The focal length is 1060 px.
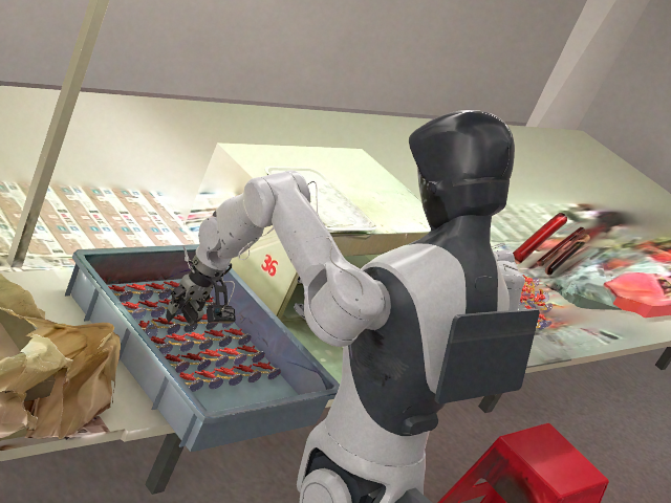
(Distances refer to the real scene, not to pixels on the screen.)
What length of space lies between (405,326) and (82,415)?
2.342 feet

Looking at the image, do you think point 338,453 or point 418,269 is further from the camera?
point 338,453

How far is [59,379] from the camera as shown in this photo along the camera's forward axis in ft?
7.078

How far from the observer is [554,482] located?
130.13 inches

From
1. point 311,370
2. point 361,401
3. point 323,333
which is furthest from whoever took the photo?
point 311,370

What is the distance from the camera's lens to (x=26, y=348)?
213.3 cm

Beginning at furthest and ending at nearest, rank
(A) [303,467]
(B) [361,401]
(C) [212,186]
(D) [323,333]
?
(C) [212,186] > (A) [303,467] > (B) [361,401] > (D) [323,333]

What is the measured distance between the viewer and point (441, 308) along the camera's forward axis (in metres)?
2.004

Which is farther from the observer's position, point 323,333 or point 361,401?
point 361,401

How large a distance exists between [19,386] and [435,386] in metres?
0.791

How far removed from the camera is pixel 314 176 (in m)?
3.030

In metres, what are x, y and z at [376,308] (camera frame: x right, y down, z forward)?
(0.076, 0.105, 1.941)

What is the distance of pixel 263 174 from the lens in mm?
2961

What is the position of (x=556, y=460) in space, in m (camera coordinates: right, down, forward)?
(0.711, 0.674, 3.419)

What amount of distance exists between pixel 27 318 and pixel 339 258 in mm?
779

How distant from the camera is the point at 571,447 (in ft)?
11.560

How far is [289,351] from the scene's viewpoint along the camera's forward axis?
2.608 meters

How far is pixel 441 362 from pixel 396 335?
100 mm

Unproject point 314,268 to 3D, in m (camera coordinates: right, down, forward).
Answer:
(-0.040, 0.032, 1.991)

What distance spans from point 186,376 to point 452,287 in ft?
2.424

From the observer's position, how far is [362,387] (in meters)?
2.128

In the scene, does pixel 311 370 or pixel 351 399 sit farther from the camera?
pixel 311 370

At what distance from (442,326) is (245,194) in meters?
0.474
